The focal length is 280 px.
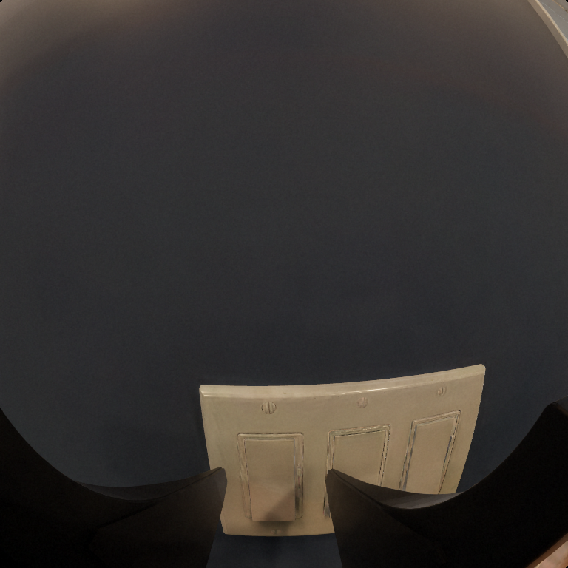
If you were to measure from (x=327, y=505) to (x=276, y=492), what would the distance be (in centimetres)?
3.3

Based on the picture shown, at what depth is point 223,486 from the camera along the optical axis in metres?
0.10

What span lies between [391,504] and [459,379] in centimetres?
10.9

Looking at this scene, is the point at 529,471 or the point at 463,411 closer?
the point at 529,471

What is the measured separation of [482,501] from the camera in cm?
1.9

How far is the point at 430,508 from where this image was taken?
0.03 meters

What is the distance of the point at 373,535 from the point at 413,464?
10.4cm

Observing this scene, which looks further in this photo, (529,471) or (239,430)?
(239,430)

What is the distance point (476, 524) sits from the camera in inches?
0.72

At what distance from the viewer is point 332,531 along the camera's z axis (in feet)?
0.41

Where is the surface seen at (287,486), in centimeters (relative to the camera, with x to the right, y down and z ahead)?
(0.2, 11.0, 12.2)

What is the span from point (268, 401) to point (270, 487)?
0.180 ft

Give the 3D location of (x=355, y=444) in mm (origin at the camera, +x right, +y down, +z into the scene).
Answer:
(37, 83, 123)

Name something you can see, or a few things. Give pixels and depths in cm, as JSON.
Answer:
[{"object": "light switch panel", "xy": [417, 401], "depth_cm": 12.4}, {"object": "light switch rocker", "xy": [425, 433], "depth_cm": 12.2}]

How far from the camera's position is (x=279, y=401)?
0.12 metres

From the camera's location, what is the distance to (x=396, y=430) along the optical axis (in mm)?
124

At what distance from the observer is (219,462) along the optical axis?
0.12 metres
